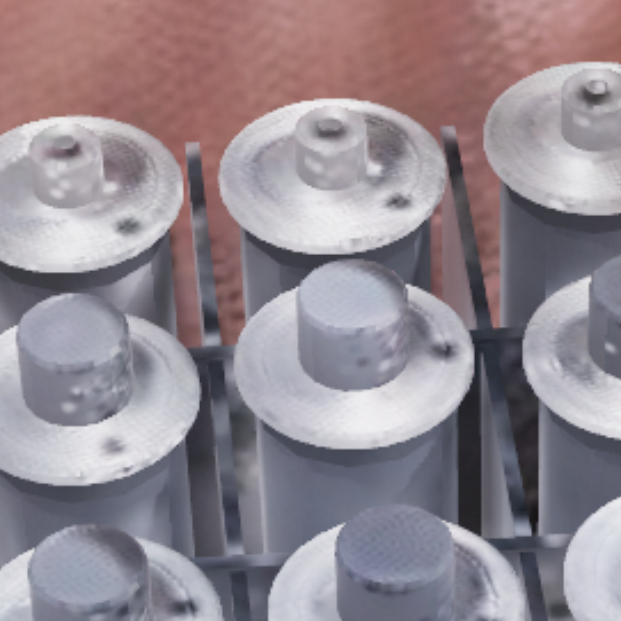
- The point at column 381, row 21 is how far from the point at column 182, row 521 in mm? Reply in plain English.
- I'd say 88mm.
- Camera-to-point at column 441, row 253 range in mm? Reply in plain English.
- About 570mm.
- The point at column 26, row 562 and the point at column 381, row 21: which of them is farther from the lens? Reply in plain English.
- The point at column 381, row 21 is the more distant one.
- Depth reading at the point at column 182, row 521 in mm? Reply in plain English.
- About 497mm from the camera.
- What depth does the camera see the point at column 519, row 333 at in mm? Reply in plain English.
- Depth: 515mm.
- From where this photo was taken, how far away is the point at column 399, row 124 in mm? Reply in plain English.
- Estimated at 525mm.
- how far away is the point at column 289, row 175 from the camera in this shot
[mm] Reply in plain English.
- 518mm from the camera.
- I'm wondering how far the point at column 441, row 253 is from the point at column 399, row 124. [mm] Reply in plain English.
- Roughly 49mm in a straight line.
